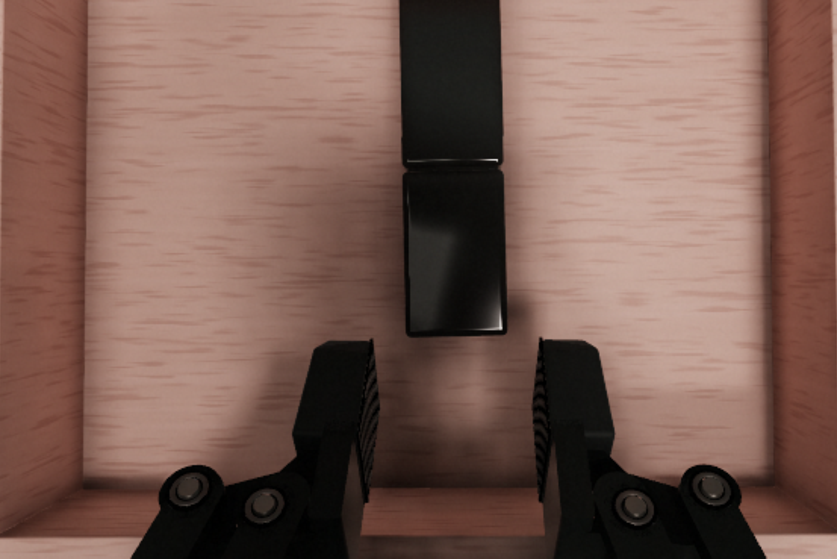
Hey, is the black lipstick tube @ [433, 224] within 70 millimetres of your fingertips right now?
Yes
